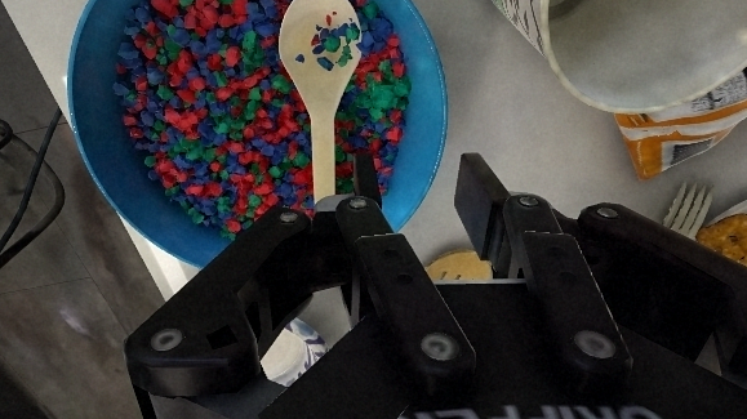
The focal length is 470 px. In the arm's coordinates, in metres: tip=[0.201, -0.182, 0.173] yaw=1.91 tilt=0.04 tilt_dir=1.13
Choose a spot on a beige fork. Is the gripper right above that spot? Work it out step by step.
Beige fork: at (685, 206)
Going straight down, the gripper lands at: (384, 101)
Gap right in the image ≈ 0.215 m
Gap up in the image ≈ -0.086 m
Image right, in the arm's axes = (cos(yaw), sin(yaw)) = (cos(1.91), sin(1.91)) = (-0.333, 0.943)
Image up, in the arm's axes = (-sin(yaw), cos(yaw)) = (-0.943, -0.333)
Move = gap right * image right + gap up * image up = 0.215 * (-0.333, 0.943) + (-0.086) * (-0.943, -0.333) = (0.010, 0.231) m
Goal = tip + move = (0.201, -0.182) + (0.010, 0.231) = (0.211, 0.049) m
Length of the move = sqrt(0.010^2 + 0.231^2) = 0.231 m
Lined up (within 0.02 m)? 0.231 >= 0.02, so no
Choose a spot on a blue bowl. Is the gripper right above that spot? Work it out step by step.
Blue bowl: at (119, 163)
Going straight down, the gripper lands at: (384, 101)
Gap right in the image ≈ -0.138 m
Gap up in the image ≈ -0.025 m
Image right, in the arm's axes = (cos(yaw), sin(yaw)) = (cos(1.91), sin(1.91)) = (-0.333, 0.943)
Image up, in the arm's axes = (-sin(yaw), cos(yaw)) = (-0.943, -0.333)
Move = gap right * image right + gap up * image up = -0.138 * (-0.333, 0.943) + (-0.025) * (-0.943, -0.333) = (0.070, -0.122) m
Goal = tip + move = (0.201, -0.182) + (0.070, -0.122) = (0.271, -0.304) m
Length of the move = sqrt(0.070^2 + (-0.122)^2) = 0.141 m
Lined up (within 0.02 m)? 0.141 >= 0.02, so no
